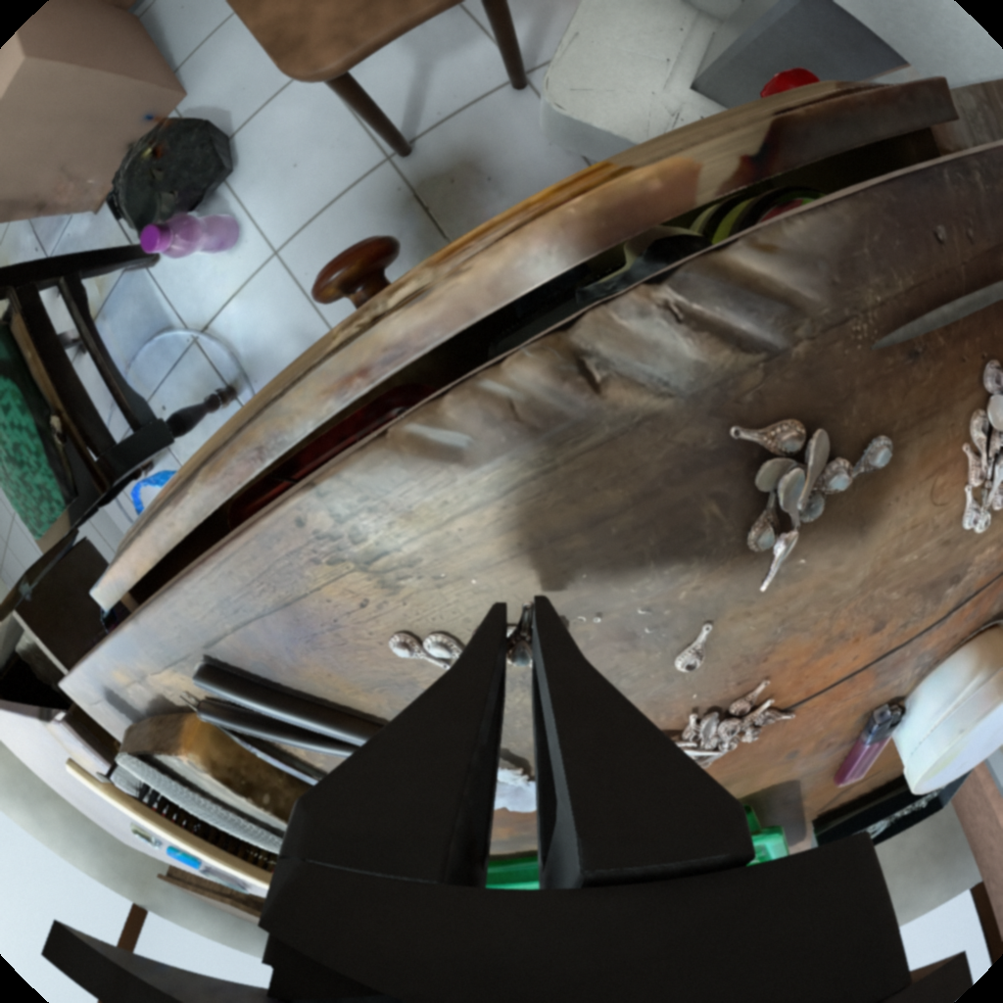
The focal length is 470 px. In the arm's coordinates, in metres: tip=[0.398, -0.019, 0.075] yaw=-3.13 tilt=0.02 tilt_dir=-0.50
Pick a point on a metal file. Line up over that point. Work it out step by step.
Metal file: pixel (946, 316)
Where the gripper would land: (521, 568)
Offset right in the picture ≈ 0.118 m
Offset up in the picture ≈ 0.086 m
Picture right, in the arm's axes = (cos(yaw), sin(yaw)) = (cos(-3.13), sin(-3.13)) = (-1.000, -0.012)
Picture up, in the arm's axes = (-sin(yaw), cos(yaw)) = (0.012, -1.000)
Move = offset right · picture right + offset up · picture up = 0.118 · (-1.000, -0.012) + 0.086 · (0.012, -1.000) = (-0.117, -0.087) m
Target = tip + move = (0.398, -0.019) + (-0.117, -0.087) = (0.281, -0.106) m
Length of the move = √((-0.117)² + (-0.087)²) = 0.146 m
Lined up to begin with (within 0.02 m)? 0.146 ≥ 0.02, so no
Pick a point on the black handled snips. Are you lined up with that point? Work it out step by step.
Black handled snips: pixel (325, 724)
Where the gripper would land: (521, 568)
Offset right in the picture ≈ -0.079 m
Offset up in the picture ≈ -0.080 m
Picture right, in the arm's axes = (cos(yaw), sin(yaw)) = (cos(-3.13), sin(-3.13)) = (-1.000, -0.012)
Picture up, in the arm's axes = (-sin(yaw), cos(yaw)) = (0.012, -1.000)
Move = offset right · picture right + offset up · picture up = -0.079 · (-1.000, -0.012) + (-0.080) · (0.012, -1.000) = (0.078, 0.081) m
Target = tip + move = (0.398, -0.019) + (0.078, 0.081) = (0.476, 0.062) m
Length of the move = √(0.078² + 0.081²) = 0.112 m
Lined up (within 0.02 m)? 0.112 ≥ 0.02, so no
